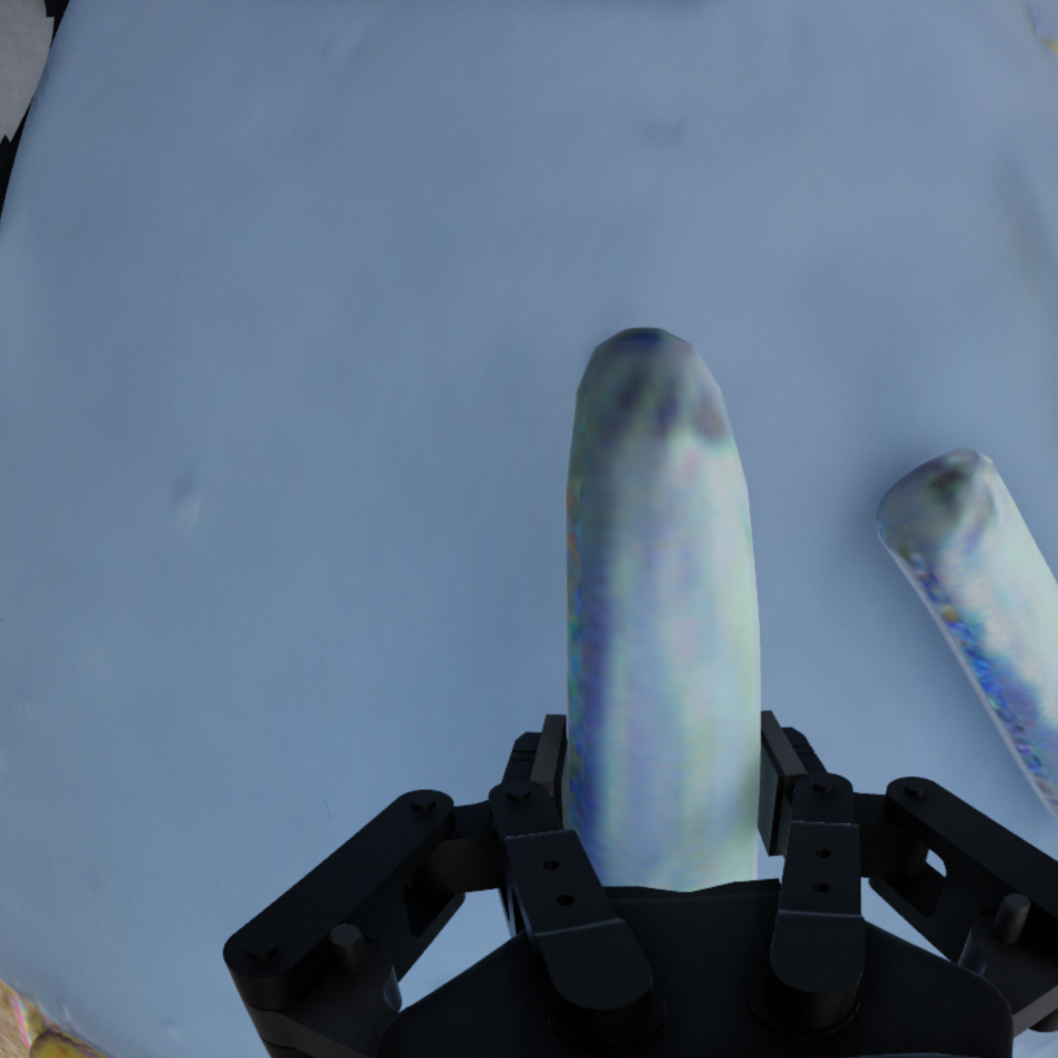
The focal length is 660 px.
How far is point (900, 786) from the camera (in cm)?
11.3
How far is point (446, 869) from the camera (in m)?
0.107
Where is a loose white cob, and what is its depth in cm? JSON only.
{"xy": [645, 775], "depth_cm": 12.4}
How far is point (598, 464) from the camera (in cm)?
12.9
